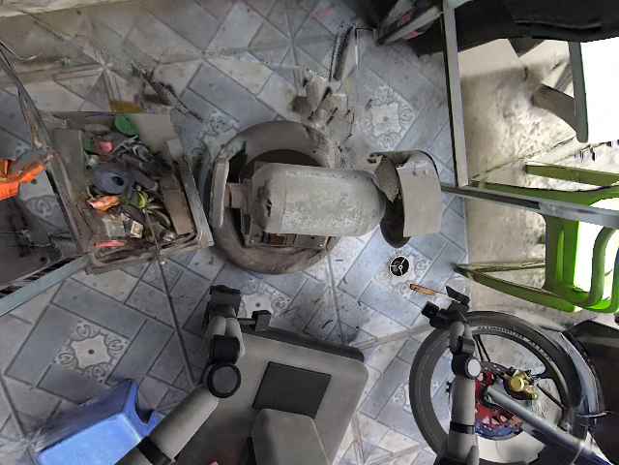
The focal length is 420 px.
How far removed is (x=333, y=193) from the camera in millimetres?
868

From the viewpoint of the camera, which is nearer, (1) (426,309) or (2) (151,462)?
(2) (151,462)

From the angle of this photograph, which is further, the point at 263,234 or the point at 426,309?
the point at 426,309

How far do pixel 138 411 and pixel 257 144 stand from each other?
2.819ft

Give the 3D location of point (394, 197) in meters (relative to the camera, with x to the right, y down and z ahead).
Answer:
(0.183, -0.076, 0.916)

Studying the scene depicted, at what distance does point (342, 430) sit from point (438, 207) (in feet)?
2.642

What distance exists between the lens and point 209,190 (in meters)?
1.156

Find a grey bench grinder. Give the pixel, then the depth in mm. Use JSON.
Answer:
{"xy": [406, 186], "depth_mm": 864}

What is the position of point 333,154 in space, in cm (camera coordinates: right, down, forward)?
(6.8, -22.3, 120.9)

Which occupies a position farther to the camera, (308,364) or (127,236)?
(308,364)

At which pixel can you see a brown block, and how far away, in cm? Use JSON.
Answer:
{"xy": [173, 204], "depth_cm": 101.0}

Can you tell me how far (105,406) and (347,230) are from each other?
0.897 m

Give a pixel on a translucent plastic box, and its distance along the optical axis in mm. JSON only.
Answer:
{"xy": [116, 228], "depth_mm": 983}

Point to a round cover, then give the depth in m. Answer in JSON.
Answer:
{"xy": [400, 268], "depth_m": 1.406}

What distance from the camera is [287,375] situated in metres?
1.208

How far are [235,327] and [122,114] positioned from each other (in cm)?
54.3

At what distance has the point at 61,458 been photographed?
3.853 feet

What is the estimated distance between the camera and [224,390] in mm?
771

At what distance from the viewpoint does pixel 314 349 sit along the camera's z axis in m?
1.316

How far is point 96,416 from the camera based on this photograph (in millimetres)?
1199

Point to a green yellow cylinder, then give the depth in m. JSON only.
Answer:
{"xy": [138, 197], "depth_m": 0.975}

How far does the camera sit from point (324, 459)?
106.8cm
